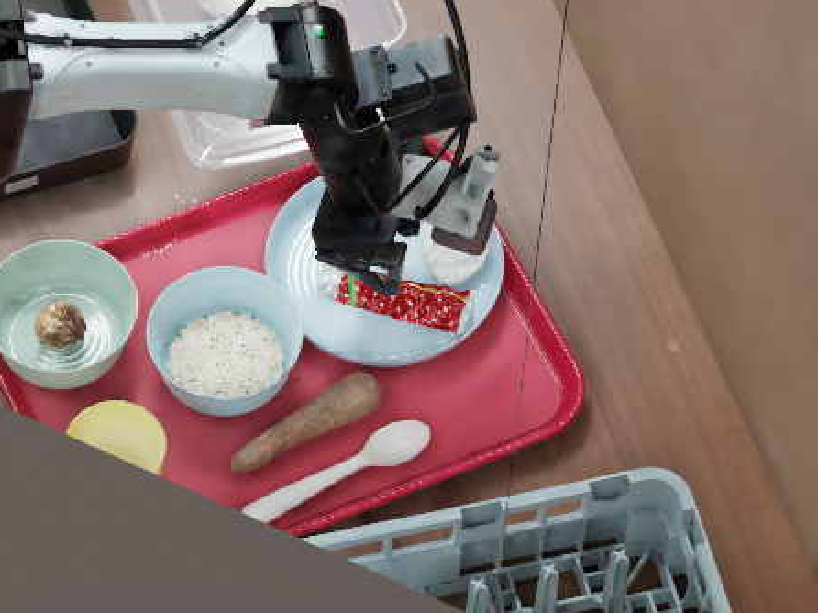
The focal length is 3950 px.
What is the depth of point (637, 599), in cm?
290.2
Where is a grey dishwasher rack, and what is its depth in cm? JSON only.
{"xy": [635, 516], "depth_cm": 289.0}
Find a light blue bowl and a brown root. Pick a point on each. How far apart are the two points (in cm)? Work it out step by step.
Light blue bowl: pixel (213, 283), depth ≈ 303.5 cm
Brown root: pixel (281, 437), depth ≈ 297.3 cm
Offset across the image ≈ 12.5 cm
Depth offset = 303.5 - 297.3 = 6.2 cm
Distance = √(offset across the image² + depth offset²) = √(12.5² + 6.2²) = 14.0 cm
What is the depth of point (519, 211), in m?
3.115
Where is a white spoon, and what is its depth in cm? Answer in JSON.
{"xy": [391, 439], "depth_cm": 298.9}
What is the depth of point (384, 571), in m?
2.873
